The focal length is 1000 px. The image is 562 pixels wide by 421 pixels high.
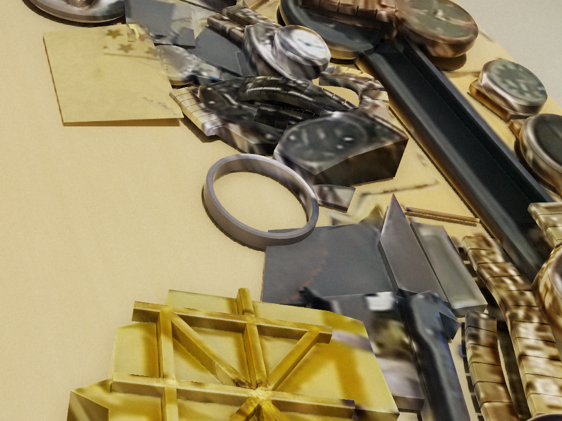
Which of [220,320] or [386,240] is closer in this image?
[220,320]

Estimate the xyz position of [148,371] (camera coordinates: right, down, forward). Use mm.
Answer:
(-26, 31, 193)

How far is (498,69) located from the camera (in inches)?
13.77

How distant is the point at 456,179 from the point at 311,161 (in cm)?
4.8

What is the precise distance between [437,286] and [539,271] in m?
0.028

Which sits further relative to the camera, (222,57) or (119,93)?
(222,57)

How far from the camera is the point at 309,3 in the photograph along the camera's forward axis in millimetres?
355

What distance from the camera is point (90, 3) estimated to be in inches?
12.95

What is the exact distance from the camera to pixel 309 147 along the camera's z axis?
0.942ft

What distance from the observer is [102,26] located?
0.323 m

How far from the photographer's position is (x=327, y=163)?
0.933ft

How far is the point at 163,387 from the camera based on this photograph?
0.613ft

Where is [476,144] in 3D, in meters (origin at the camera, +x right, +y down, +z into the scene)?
(0.063, -0.021, 0.320)

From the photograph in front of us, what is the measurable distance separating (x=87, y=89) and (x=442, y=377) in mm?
138

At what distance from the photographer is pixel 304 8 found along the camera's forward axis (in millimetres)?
357

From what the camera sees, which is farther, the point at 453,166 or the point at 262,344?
the point at 453,166

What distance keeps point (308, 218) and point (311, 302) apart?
0.121 feet
